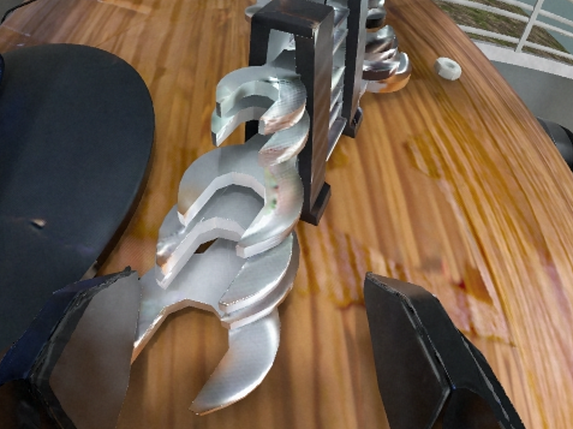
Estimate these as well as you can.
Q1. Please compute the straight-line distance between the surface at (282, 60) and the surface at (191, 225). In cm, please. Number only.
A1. 5

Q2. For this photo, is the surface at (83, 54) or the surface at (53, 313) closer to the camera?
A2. surface at (53, 313)

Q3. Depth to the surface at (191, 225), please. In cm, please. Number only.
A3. 9

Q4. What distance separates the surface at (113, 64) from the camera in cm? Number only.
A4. 16

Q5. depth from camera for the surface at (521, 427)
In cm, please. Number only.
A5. 4

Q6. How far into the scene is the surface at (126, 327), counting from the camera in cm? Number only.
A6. 8

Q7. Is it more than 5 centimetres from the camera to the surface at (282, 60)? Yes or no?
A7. yes

